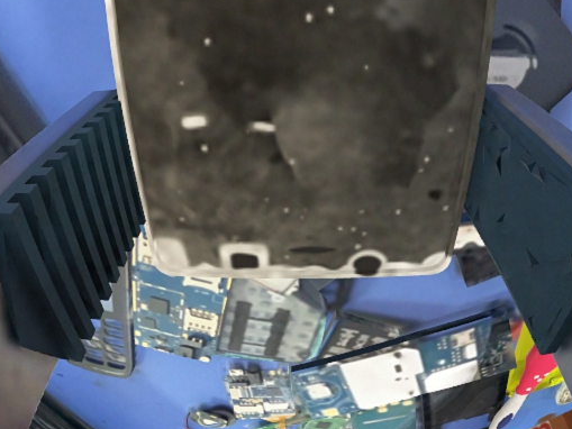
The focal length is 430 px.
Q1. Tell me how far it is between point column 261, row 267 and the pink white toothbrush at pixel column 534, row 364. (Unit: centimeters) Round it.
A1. 17

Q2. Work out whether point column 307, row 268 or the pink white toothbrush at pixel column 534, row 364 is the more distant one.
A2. pink white toothbrush at pixel column 534, row 364

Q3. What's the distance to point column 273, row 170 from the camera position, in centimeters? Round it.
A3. 7

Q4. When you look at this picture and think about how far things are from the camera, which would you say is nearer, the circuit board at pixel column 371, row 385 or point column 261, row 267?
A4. point column 261, row 267

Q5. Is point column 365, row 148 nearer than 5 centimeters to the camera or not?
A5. no

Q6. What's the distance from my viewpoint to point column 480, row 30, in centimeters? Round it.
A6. 6

